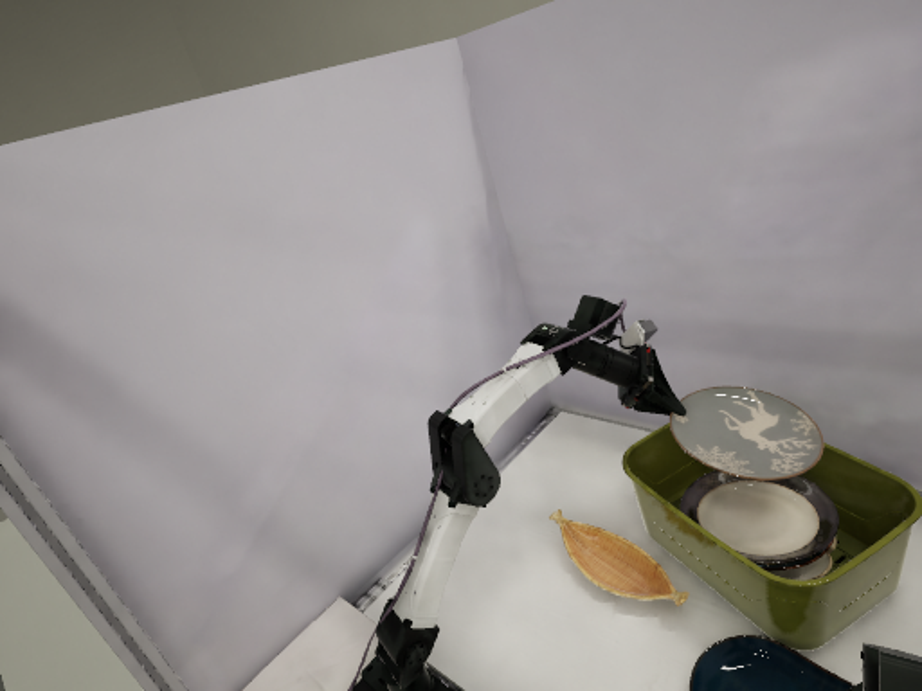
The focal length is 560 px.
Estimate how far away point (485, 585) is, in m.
1.054
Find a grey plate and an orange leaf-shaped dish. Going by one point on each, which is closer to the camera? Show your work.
Grey plate: pixel (741, 447), depth ≈ 86.6 cm
Orange leaf-shaped dish: pixel (629, 562), depth ≈ 100.3 cm
Compare the depths: 86.6 < 100.3
Closer to the camera: grey plate
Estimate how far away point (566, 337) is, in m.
0.861
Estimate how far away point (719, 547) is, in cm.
81.6
